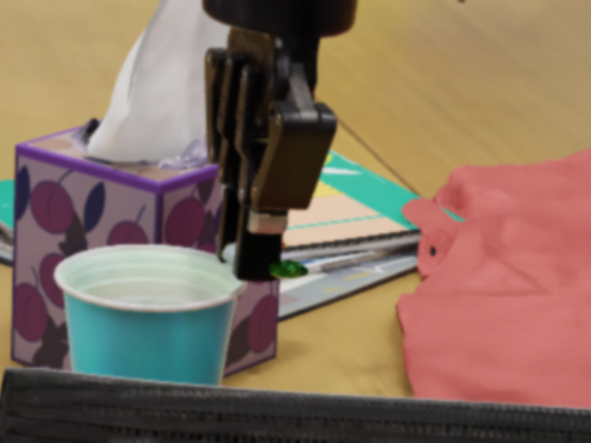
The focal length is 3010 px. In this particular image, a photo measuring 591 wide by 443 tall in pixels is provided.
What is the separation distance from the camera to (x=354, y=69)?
2.377 metres

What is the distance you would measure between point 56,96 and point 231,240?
787 mm

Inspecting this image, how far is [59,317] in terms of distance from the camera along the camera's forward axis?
1.685 metres

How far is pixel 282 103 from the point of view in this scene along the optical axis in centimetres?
141.3

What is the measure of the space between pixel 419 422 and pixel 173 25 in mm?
481

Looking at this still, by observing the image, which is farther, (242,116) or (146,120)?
(146,120)

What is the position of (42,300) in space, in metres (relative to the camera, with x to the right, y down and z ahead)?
(-0.142, 0.044, 1.690)

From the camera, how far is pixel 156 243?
1628 millimetres

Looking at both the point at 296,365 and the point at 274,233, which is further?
the point at 296,365

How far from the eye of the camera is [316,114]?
4.621ft

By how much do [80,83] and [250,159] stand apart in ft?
2.836

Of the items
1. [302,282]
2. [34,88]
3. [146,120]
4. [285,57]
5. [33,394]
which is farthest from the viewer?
[34,88]

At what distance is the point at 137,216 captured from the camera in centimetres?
163.2

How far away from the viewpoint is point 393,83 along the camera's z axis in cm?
234.2

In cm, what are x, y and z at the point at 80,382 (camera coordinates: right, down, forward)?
(-8.5, 6.4, 119.6)

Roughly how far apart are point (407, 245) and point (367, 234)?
0.089 feet

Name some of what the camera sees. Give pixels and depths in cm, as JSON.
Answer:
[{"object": "grey magazine", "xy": [336, 279], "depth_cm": 186.8}, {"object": "mint", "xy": [280, 268], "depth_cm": 146.7}]

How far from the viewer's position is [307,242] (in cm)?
188.5
